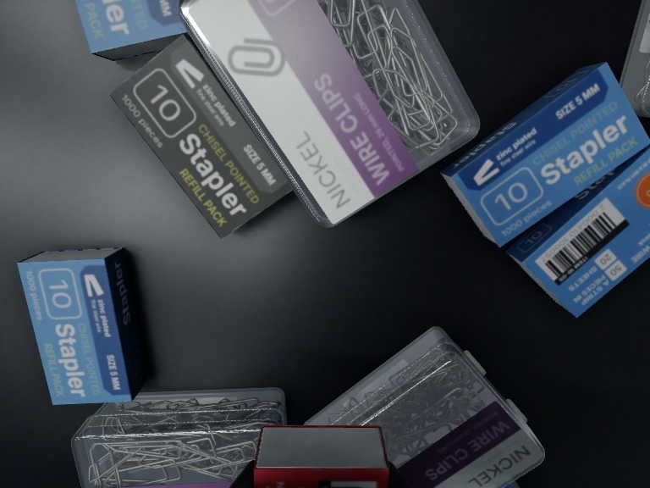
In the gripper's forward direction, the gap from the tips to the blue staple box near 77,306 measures 0.041 metres.
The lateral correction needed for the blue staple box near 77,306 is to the left.
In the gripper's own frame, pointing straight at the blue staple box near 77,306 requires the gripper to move up.
